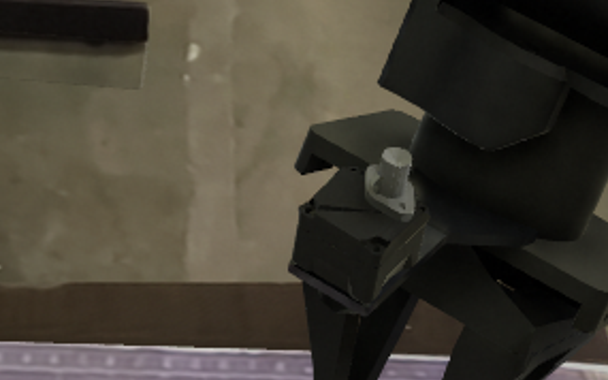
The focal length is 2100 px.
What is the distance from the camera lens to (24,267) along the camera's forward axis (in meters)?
1.824

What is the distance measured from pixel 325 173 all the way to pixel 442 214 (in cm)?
137.9

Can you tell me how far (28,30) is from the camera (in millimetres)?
1965

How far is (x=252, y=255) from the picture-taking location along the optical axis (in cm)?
186.3

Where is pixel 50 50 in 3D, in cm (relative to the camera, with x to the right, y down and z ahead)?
(-24.0, -13.2, 197.7)

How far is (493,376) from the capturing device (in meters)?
0.590

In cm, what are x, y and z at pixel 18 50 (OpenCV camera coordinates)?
(-27.0, -13.2, 197.7)

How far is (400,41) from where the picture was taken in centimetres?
59.6

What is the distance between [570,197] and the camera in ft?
1.946

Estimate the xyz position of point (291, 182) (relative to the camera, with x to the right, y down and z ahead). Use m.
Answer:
(-0.012, -0.007, 1.936)

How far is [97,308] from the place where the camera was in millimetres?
751

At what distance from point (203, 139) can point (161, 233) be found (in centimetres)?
13.3

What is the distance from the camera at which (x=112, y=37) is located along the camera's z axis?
197.0 cm

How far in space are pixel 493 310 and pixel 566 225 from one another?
1.32 inches

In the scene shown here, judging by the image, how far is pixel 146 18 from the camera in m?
1.991

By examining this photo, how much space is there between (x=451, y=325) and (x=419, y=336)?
0.014 metres
